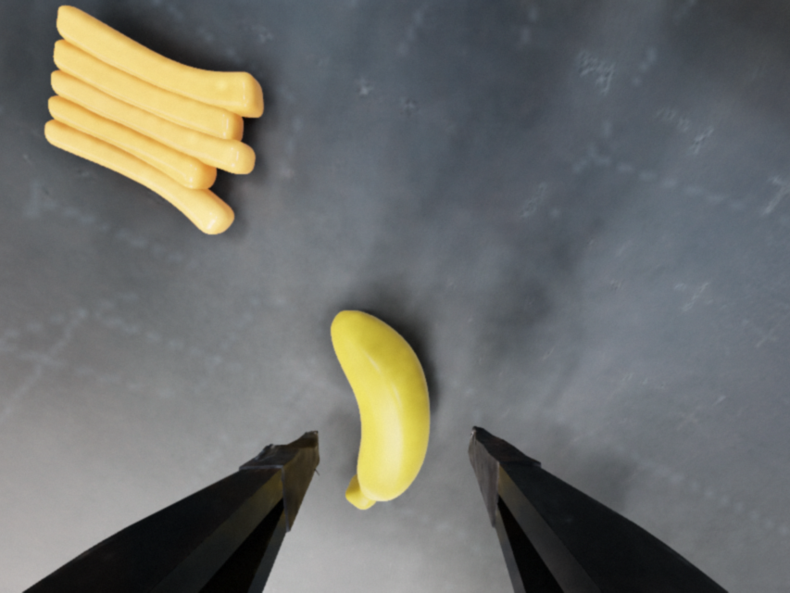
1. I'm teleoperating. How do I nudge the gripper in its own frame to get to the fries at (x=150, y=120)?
80 millimetres to the left, 115 millimetres up, 13 millimetres forward
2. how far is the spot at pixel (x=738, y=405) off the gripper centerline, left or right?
161 millimetres to the right
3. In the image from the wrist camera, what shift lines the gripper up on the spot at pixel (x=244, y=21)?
50 millimetres to the left, 147 millimetres up
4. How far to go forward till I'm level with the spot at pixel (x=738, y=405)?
about 23 millimetres
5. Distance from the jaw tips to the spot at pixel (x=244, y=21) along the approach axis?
about 24 millimetres
